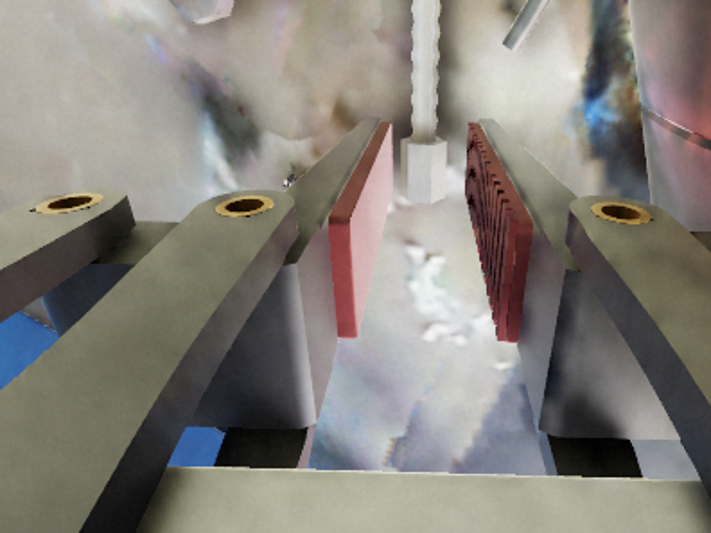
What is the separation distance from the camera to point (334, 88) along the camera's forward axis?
12.7 centimetres

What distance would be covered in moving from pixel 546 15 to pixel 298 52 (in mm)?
73

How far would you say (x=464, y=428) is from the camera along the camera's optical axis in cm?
18.5

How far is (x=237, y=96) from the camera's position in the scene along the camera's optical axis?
139 millimetres

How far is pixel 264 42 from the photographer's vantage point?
12.6cm

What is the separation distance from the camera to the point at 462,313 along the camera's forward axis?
0.508 feet

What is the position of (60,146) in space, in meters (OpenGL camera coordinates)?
(-0.108, 0.049, -0.174)

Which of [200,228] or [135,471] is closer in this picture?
[135,471]

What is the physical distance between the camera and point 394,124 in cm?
12.6

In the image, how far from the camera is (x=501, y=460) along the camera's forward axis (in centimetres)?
18.8

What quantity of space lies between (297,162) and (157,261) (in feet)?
0.369

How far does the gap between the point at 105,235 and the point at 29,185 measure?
0.177m

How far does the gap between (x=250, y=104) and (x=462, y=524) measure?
141 millimetres

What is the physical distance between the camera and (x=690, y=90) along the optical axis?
5.5 centimetres

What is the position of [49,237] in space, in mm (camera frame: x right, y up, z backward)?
(-27, 4, -44)

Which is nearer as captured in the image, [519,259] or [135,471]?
[135,471]

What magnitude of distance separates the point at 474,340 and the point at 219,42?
13.6cm

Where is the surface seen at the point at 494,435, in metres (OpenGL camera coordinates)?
(0.063, -0.070, -0.182)

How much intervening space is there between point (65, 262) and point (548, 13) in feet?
0.380

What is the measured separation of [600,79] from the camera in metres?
0.100
